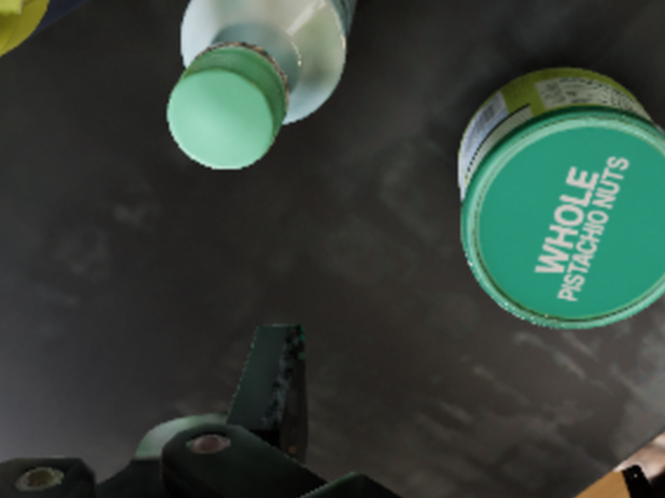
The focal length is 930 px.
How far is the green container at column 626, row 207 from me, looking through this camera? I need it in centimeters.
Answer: 32.6 centimeters
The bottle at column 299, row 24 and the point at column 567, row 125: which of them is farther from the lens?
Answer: the point at column 567, row 125
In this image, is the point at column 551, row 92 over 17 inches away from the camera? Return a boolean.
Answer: false
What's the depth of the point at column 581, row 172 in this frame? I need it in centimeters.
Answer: 32.2 centimeters
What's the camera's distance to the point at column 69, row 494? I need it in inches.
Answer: 4.1 inches
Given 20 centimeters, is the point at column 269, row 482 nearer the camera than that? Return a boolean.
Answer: true
